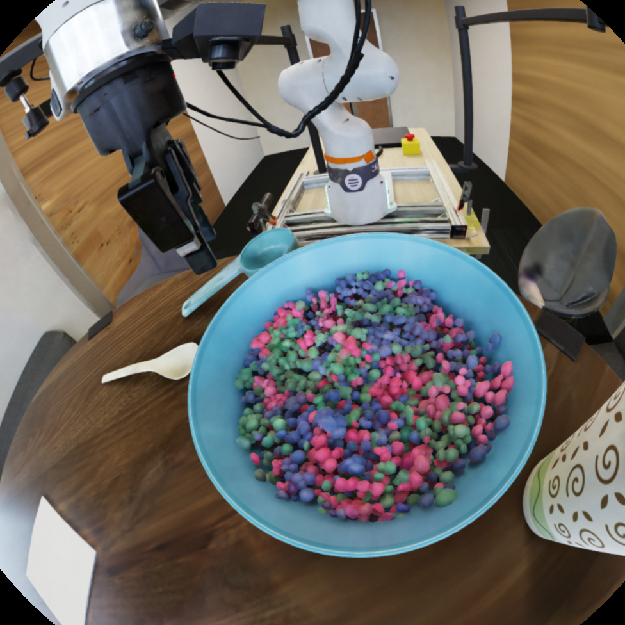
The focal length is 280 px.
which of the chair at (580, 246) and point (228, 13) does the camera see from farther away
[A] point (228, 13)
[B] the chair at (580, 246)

B

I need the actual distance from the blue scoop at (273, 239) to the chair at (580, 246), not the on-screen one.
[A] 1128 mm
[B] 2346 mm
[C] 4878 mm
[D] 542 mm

A

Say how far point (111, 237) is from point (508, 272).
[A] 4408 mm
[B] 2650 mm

B

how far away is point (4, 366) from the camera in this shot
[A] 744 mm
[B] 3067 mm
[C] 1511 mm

A

